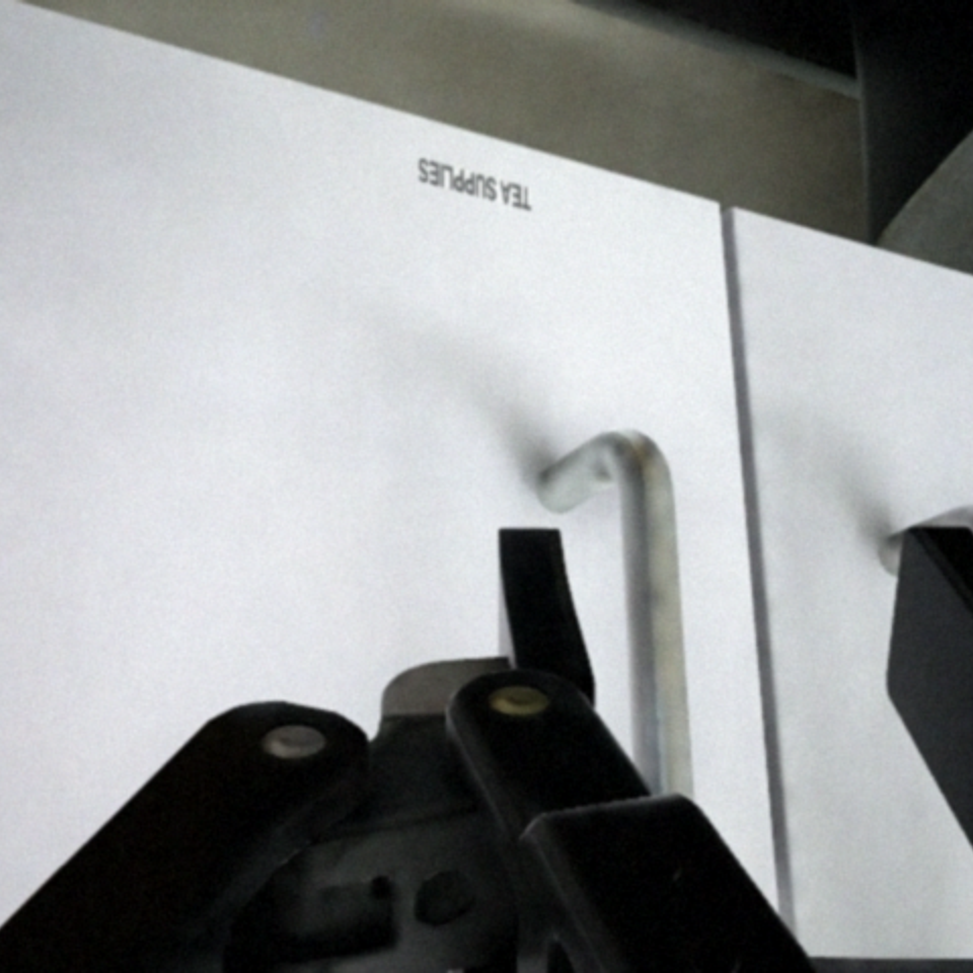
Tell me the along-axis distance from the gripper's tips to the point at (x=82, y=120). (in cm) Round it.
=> Estimated 11 cm.
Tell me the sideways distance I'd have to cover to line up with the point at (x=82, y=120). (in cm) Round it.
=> About 10 cm to the left, I think.
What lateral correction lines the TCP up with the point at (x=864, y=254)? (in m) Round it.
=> Should be 0.07 m to the right.
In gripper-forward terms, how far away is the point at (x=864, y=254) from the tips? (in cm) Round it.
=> 19 cm ahead.
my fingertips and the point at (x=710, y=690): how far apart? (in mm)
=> I'd put it at 117 mm.
